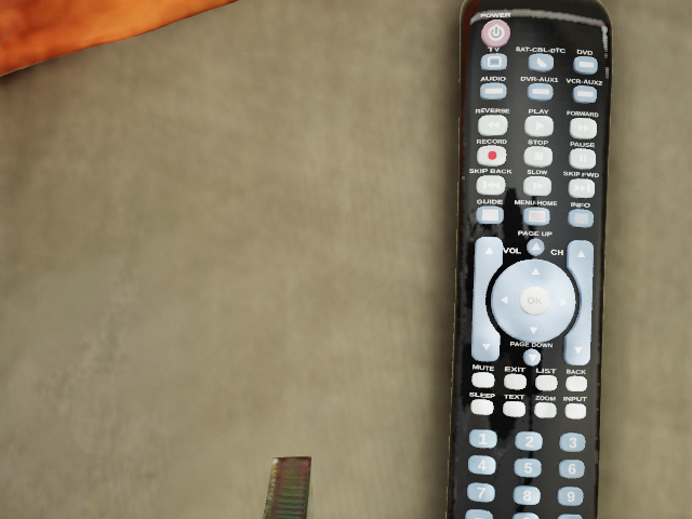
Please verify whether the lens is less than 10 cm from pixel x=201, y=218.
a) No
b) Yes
a
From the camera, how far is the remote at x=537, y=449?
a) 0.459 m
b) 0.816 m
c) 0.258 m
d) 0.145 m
c
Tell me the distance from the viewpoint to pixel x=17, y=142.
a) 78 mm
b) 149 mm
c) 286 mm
c
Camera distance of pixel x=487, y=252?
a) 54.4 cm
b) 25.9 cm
b
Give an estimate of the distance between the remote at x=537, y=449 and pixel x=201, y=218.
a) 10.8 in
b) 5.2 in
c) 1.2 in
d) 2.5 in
b
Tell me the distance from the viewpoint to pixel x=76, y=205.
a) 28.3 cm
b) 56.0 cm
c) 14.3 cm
a
